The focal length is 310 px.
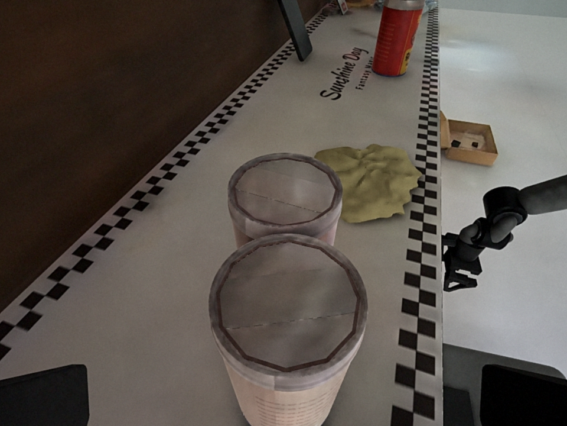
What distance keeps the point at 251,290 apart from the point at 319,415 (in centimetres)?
8.4

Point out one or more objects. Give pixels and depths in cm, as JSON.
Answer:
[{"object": "red snack can", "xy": [398, 41], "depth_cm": 53.5}, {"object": "pale pink can", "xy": [335, 193], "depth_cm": 17.3}, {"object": "black phone", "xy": [300, 28], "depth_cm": 62.4}]

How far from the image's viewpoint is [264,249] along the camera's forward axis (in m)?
0.15

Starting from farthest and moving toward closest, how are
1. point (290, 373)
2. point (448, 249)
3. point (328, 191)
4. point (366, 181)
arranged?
1. point (448, 249)
2. point (366, 181)
3. point (328, 191)
4. point (290, 373)

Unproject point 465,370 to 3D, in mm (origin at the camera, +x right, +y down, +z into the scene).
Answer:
(508, 440, 876)

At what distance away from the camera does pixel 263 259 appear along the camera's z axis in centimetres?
14.2

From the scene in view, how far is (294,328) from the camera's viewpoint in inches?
4.70

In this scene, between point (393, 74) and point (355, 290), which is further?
point (393, 74)

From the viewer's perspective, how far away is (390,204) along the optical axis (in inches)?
12.81

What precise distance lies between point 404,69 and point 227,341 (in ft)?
1.99

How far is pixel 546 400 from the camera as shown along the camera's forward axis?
0.05 metres

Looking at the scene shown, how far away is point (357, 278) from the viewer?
0.437 ft

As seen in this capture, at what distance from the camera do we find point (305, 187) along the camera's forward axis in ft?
0.58

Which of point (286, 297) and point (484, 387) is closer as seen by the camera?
point (484, 387)

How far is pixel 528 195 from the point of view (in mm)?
559

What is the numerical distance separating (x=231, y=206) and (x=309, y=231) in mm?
44

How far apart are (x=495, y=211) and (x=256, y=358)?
621 millimetres

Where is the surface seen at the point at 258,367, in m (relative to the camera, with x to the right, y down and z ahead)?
(-0.008, 0.053, 0.107)
